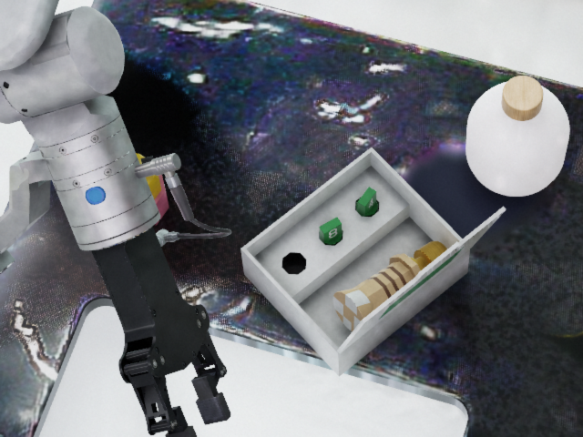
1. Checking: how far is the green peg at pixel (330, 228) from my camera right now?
The green peg at pixel (330, 228) sits about 1.55 m away.
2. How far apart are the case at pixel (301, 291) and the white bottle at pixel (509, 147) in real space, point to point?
Close to 0.19 m.
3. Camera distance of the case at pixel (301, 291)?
1.55 m or so.
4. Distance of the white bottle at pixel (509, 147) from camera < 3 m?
yes
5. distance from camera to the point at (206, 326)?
Roughly 1.41 m.
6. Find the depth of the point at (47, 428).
It's about 1.56 m away.
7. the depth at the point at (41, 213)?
Approximately 1.39 m.
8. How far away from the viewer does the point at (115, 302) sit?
1.36 m from the camera.
